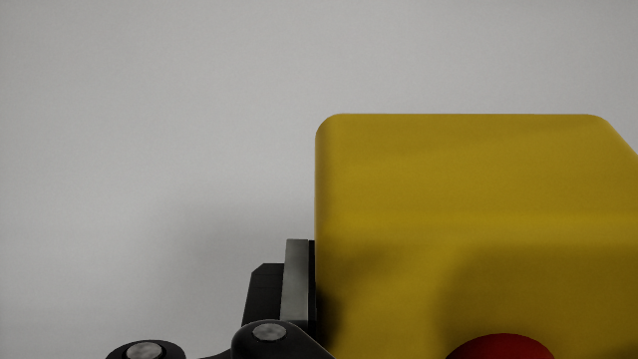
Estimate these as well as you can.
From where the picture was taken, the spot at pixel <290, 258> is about 0.148 m away.
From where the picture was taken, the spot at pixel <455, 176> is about 0.144 m away.
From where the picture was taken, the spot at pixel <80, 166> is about 0.271 m away.
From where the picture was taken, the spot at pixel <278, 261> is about 0.295 m away.
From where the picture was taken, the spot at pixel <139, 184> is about 0.276 m away.
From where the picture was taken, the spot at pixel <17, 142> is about 0.266 m away.
